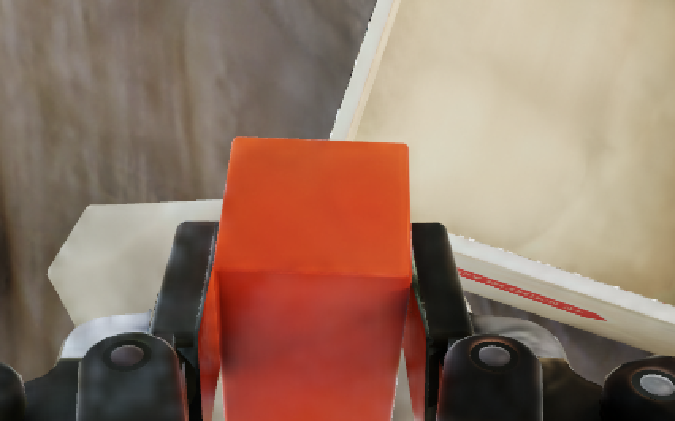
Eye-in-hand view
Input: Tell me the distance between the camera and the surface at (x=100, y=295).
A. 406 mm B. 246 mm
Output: B. 246 mm
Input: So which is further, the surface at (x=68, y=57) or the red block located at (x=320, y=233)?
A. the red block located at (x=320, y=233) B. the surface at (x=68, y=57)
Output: B. the surface at (x=68, y=57)
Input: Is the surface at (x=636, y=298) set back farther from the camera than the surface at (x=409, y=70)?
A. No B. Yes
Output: A. No
